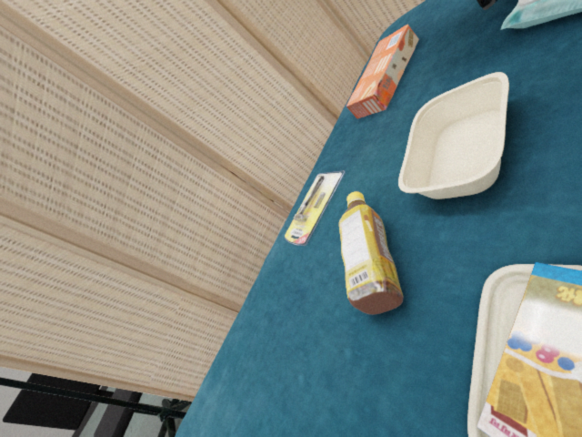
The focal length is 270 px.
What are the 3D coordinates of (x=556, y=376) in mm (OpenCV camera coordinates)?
(199, 118, 202)

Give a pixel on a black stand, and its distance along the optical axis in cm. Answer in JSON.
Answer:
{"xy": [165, 414], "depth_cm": 94.1}

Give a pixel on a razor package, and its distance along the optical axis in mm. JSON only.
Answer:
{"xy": [316, 195], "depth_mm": 651}

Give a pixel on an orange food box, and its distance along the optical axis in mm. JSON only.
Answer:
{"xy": [376, 87], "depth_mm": 610}

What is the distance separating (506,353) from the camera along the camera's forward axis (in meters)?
0.229

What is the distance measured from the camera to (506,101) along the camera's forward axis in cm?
33.4

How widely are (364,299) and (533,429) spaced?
0.173m

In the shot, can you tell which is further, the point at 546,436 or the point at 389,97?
the point at 389,97

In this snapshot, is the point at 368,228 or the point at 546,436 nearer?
the point at 546,436

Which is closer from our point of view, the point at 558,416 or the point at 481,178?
the point at 558,416

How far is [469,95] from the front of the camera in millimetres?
404

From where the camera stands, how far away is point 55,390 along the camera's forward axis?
790 mm

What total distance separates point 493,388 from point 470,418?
0.046 meters

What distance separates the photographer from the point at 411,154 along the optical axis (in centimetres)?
42.0

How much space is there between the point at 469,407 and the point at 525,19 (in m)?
0.553

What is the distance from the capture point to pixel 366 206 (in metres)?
0.426

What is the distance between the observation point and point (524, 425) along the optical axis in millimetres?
202

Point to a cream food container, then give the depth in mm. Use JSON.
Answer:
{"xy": [475, 140], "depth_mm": 399}

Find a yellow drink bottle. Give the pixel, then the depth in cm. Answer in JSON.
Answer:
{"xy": [370, 259], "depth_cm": 35.5}

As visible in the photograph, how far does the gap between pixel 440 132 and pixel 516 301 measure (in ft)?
0.968

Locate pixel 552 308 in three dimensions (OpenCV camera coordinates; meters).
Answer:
(0.215, 0.074, 0.223)

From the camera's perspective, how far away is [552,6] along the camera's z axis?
0.390 meters
